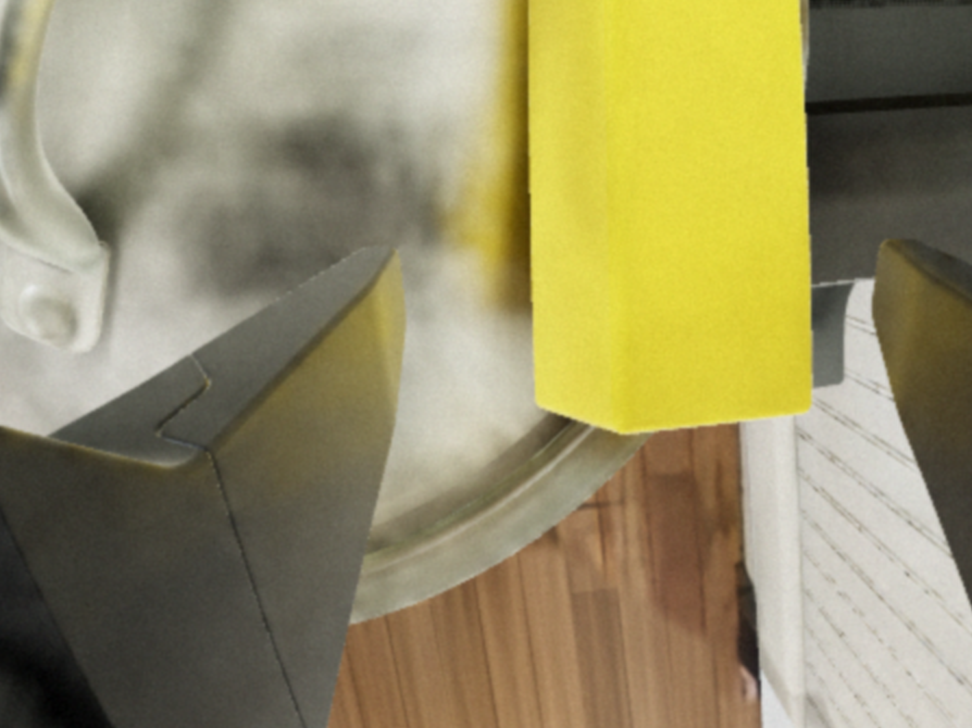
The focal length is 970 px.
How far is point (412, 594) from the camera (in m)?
0.143
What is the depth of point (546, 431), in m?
0.149
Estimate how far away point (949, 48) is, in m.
0.182
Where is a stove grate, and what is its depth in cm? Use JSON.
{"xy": [896, 185], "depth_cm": 15.3}
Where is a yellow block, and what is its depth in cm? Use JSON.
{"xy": [629, 250], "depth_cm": 10.6}
